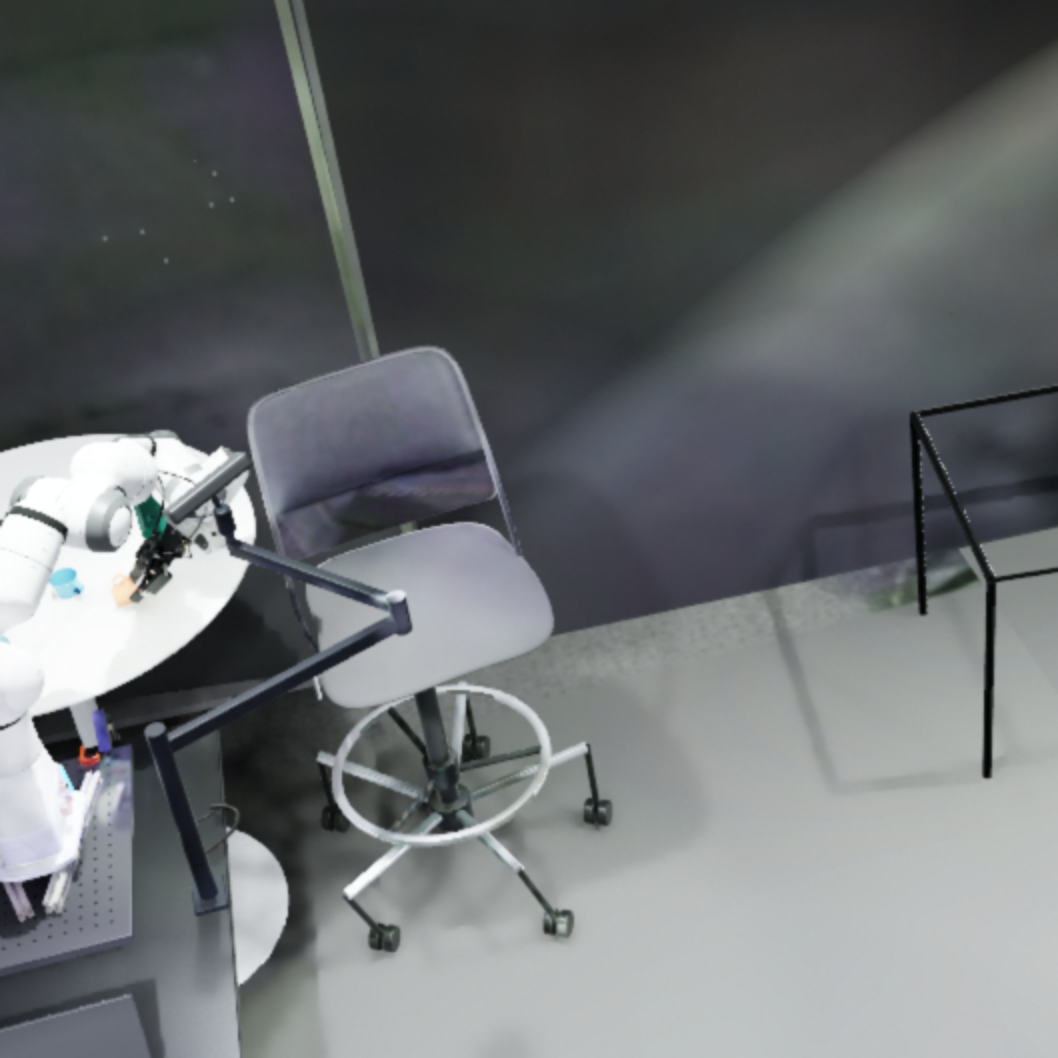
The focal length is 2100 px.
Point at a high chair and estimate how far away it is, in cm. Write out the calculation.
Pixel: (383, 417)
Edge pixels: (325, 691), (553, 622)
Size in the image = √((553 − 325)² + (691 − 622)²) = 238 px
True size ≈ 48.8 cm
Distance = focal length × true size ÷ size in the image = 2100 × 48.8 ÷ 238 = 430.6 cm
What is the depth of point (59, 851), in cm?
350.4
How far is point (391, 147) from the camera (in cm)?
465.1
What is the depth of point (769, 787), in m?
4.926
